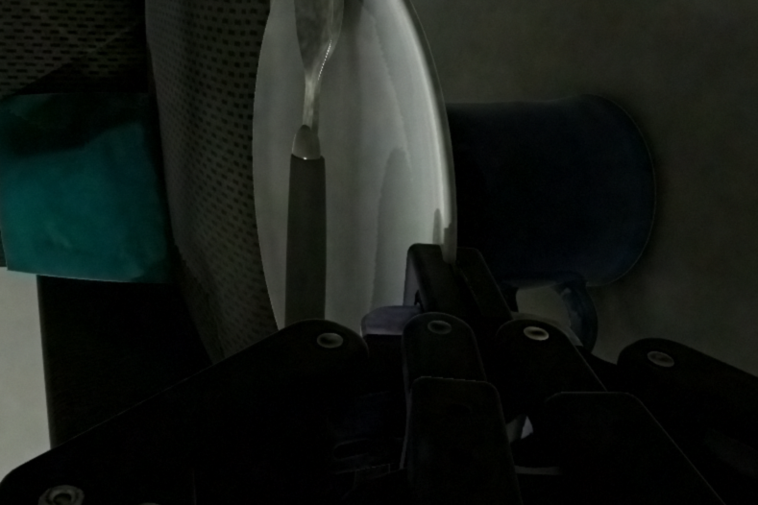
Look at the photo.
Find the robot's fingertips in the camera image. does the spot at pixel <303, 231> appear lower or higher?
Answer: higher
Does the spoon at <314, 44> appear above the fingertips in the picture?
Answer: yes
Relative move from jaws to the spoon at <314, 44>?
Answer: left by 1.1 inches, up by 1.7 inches, forward by 2.3 inches
